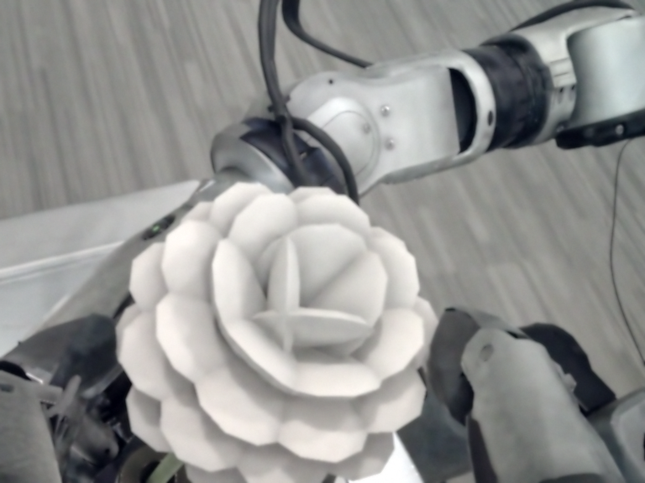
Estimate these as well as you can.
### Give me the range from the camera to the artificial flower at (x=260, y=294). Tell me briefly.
Somewhere near 11.3 cm.

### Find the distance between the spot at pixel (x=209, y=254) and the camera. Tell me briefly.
Somewhere near 11.4 cm.

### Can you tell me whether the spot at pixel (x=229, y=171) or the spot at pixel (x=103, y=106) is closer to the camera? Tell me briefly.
It looks like the spot at pixel (x=229, y=171) is nearer.

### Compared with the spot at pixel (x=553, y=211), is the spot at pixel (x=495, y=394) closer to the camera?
yes

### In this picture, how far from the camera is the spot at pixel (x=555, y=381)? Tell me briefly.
Roughly 9.9 cm from the viewpoint.

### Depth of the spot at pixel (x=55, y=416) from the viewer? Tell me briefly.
Around 9.8 cm.

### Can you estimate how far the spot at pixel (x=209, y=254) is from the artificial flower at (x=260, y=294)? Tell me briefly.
It comes to 1.1 cm.

